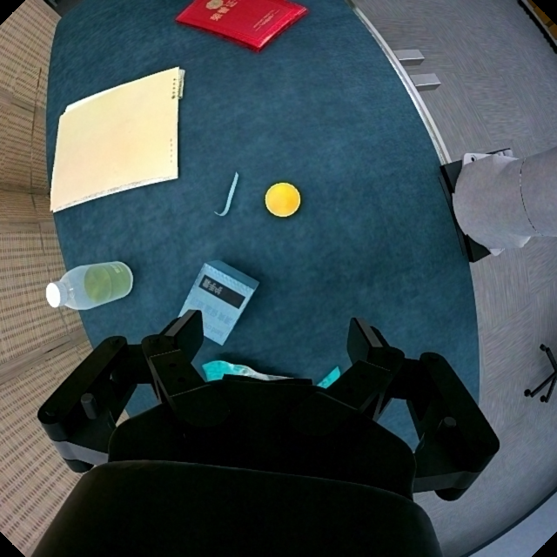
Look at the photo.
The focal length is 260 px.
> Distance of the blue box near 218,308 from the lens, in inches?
~12.4 in
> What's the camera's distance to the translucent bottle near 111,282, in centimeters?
~31.8 cm
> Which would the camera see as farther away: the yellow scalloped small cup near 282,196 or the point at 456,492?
The yellow scalloped small cup near 282,196
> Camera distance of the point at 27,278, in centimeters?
~67.2 cm
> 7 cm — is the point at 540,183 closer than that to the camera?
Nope
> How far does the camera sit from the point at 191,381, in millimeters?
~70 mm
